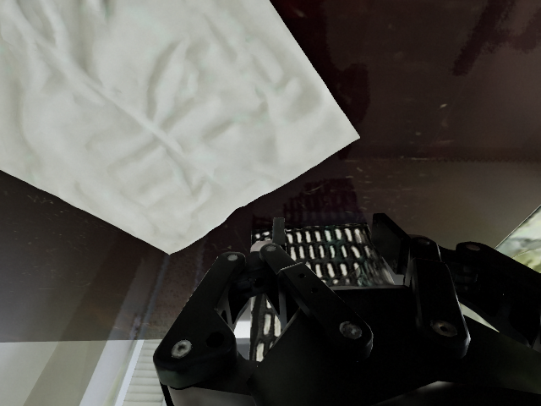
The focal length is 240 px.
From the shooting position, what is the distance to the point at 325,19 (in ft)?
0.397

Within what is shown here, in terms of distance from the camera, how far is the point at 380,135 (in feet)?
0.544

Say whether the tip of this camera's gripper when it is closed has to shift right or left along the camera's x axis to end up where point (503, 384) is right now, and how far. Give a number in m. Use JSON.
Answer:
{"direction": "right", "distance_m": 0.017}

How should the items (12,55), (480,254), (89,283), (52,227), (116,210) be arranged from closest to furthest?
1. (480,254)
2. (12,55)
3. (116,210)
4. (52,227)
5. (89,283)

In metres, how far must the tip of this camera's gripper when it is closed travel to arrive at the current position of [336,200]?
0.046

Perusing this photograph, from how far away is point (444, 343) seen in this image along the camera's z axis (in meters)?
0.063

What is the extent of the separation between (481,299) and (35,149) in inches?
10.59

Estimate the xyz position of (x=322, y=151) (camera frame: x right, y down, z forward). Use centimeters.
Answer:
(3.6, -3.5, 16.8)

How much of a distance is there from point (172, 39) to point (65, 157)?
11.4cm

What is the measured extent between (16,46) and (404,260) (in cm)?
22.5

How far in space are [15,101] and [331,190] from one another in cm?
21.5

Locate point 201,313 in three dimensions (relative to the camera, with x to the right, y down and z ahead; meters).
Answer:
(-0.024, 0.038, 0.083)

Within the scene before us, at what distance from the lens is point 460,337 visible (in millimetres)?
64

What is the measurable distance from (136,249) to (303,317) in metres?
0.227

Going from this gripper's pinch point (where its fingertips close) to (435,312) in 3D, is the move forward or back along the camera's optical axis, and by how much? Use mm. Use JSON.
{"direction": "back", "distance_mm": 96}

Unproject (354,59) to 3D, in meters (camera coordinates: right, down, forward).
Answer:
(0.046, -0.079, 0.134)

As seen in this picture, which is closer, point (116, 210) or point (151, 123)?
point (151, 123)

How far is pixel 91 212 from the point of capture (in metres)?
0.207

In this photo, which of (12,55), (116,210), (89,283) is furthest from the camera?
(89,283)

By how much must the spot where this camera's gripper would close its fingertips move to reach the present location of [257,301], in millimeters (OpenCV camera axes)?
(-49, 57, 11)

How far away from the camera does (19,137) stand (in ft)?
0.521

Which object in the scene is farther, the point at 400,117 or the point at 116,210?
the point at 116,210

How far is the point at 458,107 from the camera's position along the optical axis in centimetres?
15.3

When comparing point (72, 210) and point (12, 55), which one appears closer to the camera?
point (12, 55)

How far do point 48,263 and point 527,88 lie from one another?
0.438m

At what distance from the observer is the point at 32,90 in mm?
135

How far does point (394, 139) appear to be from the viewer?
6.62 inches
